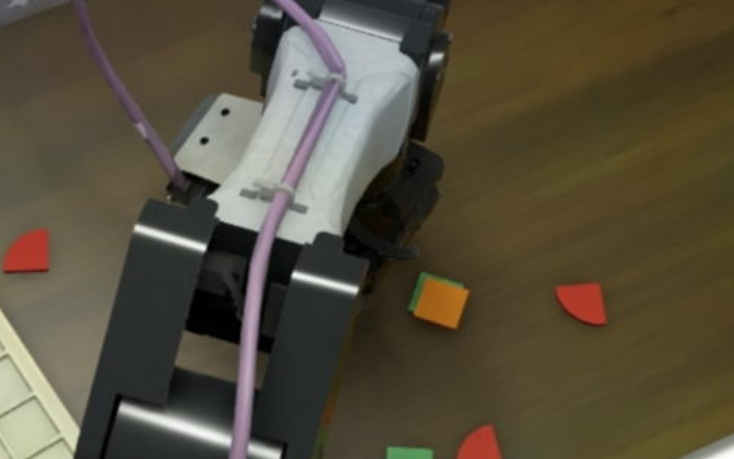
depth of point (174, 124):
1.70 m
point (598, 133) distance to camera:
1.72 m
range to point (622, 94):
1.73 m
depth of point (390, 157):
1.33 m
